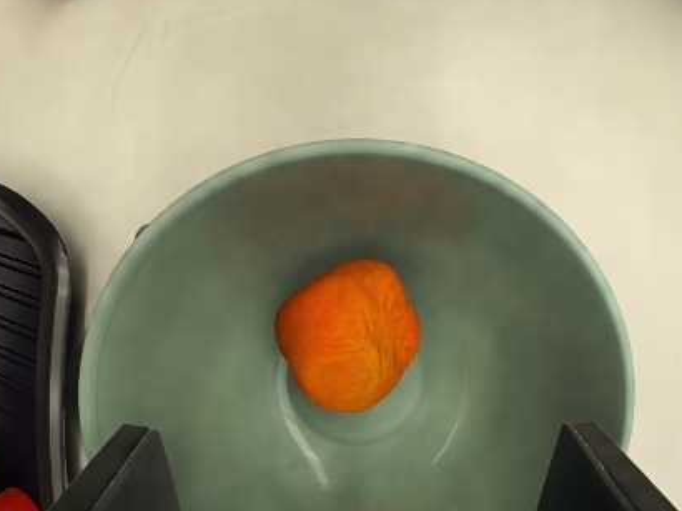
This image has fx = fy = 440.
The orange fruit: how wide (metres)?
0.048 meters
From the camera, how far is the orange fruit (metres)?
0.138 meters
